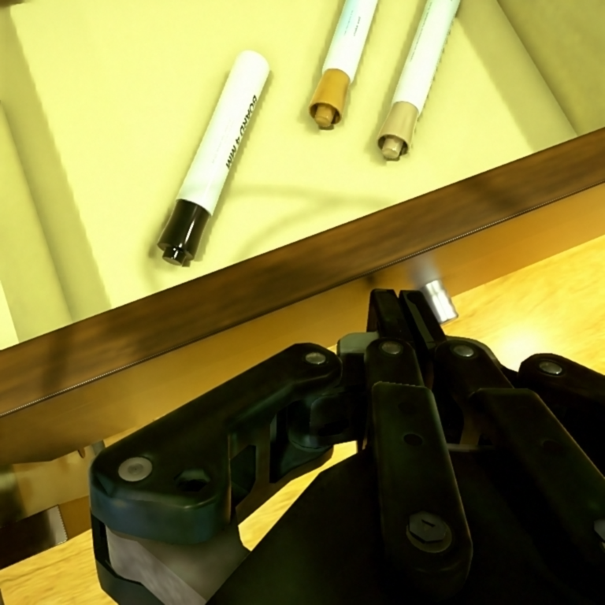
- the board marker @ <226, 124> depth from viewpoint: 26 centimeters
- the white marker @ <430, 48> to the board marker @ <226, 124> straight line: 12 centimeters
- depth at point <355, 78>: 29 centimeters
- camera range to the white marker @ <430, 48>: 28 centimeters
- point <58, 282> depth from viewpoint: 25 centimeters
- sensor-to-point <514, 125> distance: 29 centimeters
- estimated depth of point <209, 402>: 10 centimeters
